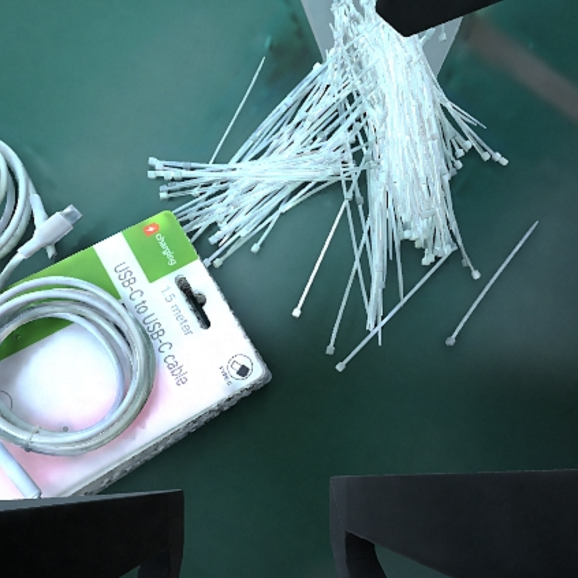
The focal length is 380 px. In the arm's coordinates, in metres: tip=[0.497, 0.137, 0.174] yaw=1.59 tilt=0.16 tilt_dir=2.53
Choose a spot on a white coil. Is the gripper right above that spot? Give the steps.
White coil: pixel (3, 321)
Where the gripper would land: (233, 436)
Gap right in the image ≈ -0.106 m
Gap up in the image ≈ 0.057 m
Image right, in the arm's axes = (cos(yaw), sin(yaw)) = (cos(1.59), sin(1.59)) = (-0.019, 1.000)
Image up, in the arm's axes = (-sin(yaw), cos(yaw)) = (-1.000, -0.019)
Move = gap right * image right + gap up * image up = -0.106 * (-0.019, 1.000) + 0.057 * (-1.000, -0.019) = (-0.055, -0.107) m
New position = tip + move = (0.497, 0.137) + (-0.055, -0.107) = (0.442, 0.030) m
Length of the move = sqrt((-0.055)^2 + (-0.107)^2) = 0.120 m
Lined up (within 0.02 m)? 0.120 >= 0.02, so no
